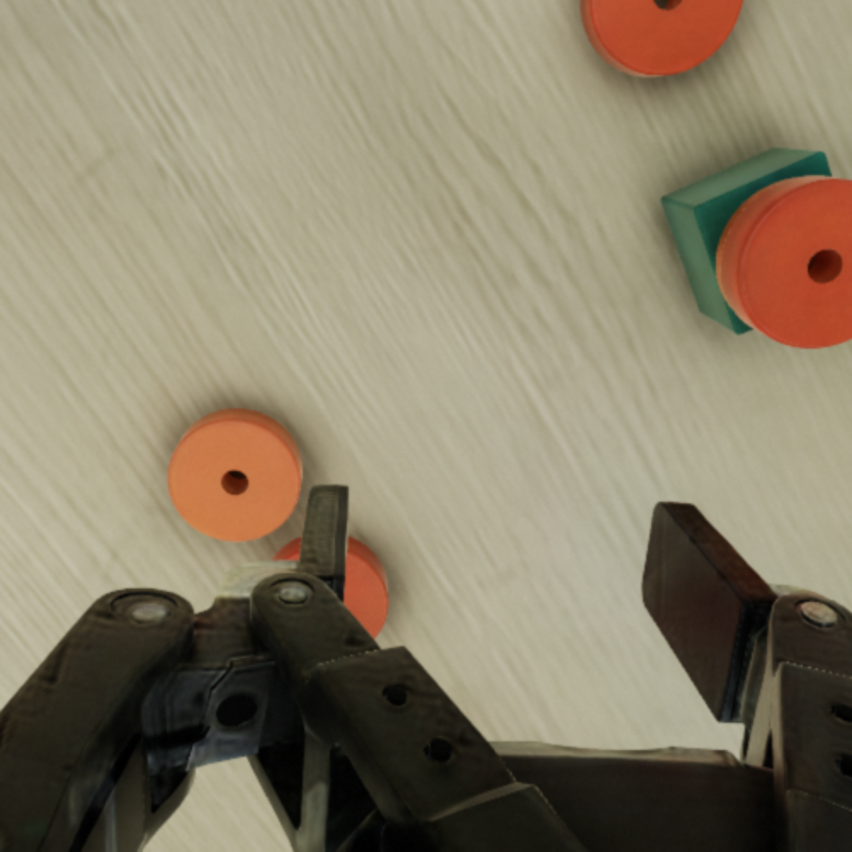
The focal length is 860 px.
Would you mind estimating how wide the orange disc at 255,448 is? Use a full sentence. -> Width-wise, the orange disc at 255,448 comes in at 3.6 cm.
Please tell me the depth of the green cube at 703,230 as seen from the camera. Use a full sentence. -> The distance from the camera to the green cube at 703,230 is 20.0 cm.
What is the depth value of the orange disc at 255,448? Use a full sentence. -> The orange disc at 255,448 has a depth from the camera of 22.9 cm.
